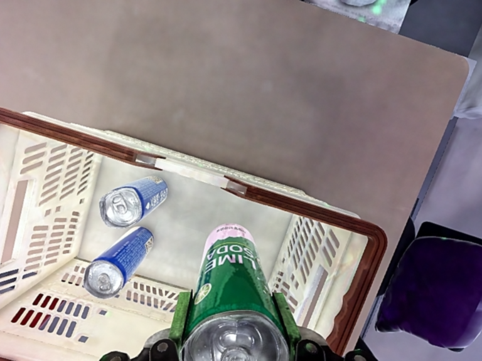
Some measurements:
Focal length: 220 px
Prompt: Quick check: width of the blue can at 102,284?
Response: Somewhere near 5.0 centimetres.

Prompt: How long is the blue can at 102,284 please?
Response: About 12.9 centimetres.

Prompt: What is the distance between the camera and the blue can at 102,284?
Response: Depth: 28.2 centimetres.

